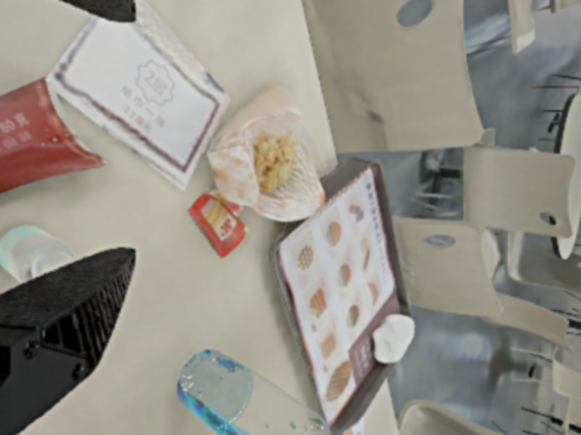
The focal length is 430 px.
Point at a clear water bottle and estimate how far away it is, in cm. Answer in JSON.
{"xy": [264, 408], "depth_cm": 40.4}
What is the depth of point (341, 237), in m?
0.700
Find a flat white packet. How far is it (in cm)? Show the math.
Location: (175, 113)
Endpoints: (81, 29), (213, 132)
Size in the image = √((213 - 81)² + (132 - 29)²) = 167 px
Actual size ≈ 17.1 cm
Depth = focal length · actual size / size in the image = 430 · 17.1 / 167 = 44.0 cm
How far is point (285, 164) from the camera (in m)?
0.539
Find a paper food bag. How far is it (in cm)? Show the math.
Location: (264, 112)
Endpoints: (238, 111), (296, 220)
Size in the image = √((296 - 238)² + (220 - 111)²) = 123 px
Actual size ≈ 15.4 cm
Depth = focal length · actual size / size in the image = 430 · 15.4 / 123 = 53.8 cm
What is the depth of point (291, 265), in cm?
61.3
